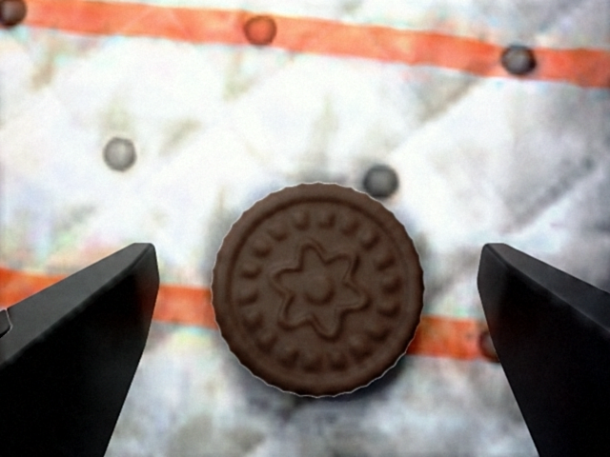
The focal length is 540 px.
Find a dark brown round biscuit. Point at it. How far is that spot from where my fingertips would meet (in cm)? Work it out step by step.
Where the fingertips would meet: at (318, 266), depth ≈ 11.4 cm
Dark brown round biscuit: at (291, 267), depth ≈ 11.9 cm
Forward = object depth − fingertip depth = 11.9 − 11.4 = 0.5 cm
Right of the fingertips ≈ -0.6 cm
Down from the fingertips ≈ 0.1 cm
Straight-line distance = √(forward² + right² + down²) = √(0.5² + (-0.6)² + 0.1²) = 0.8 cm
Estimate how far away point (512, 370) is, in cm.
9.8
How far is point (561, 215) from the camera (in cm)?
13.1
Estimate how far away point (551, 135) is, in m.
0.133
